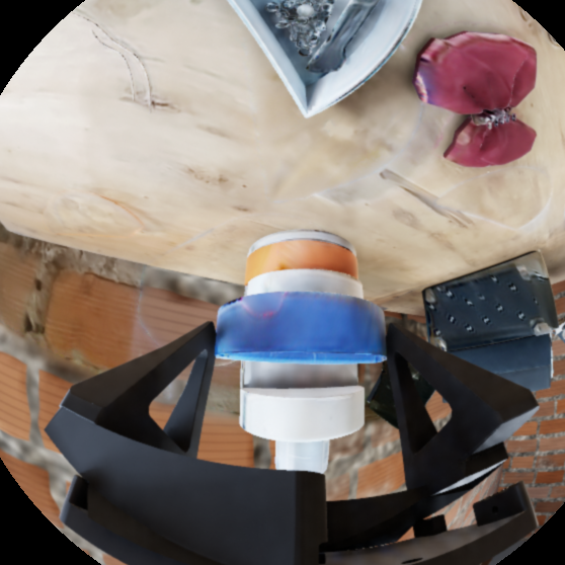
farthest of the dark red bow near 468,75 and the surface at 228,439	the surface at 228,439
depth to the surface at 383,229	167 millimetres
distance camera to the surface at 463,130	68 millimetres
